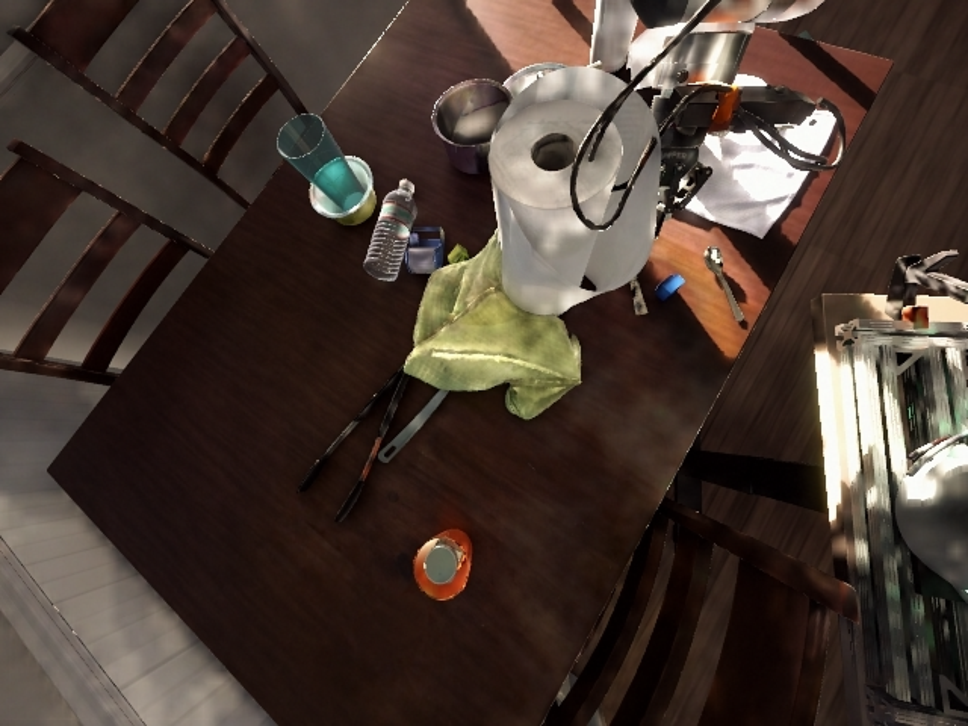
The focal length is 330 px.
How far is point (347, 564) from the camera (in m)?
0.537
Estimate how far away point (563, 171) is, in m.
0.311
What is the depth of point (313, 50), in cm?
118.8
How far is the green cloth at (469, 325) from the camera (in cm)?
57.2
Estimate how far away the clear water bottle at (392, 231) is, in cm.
63.2
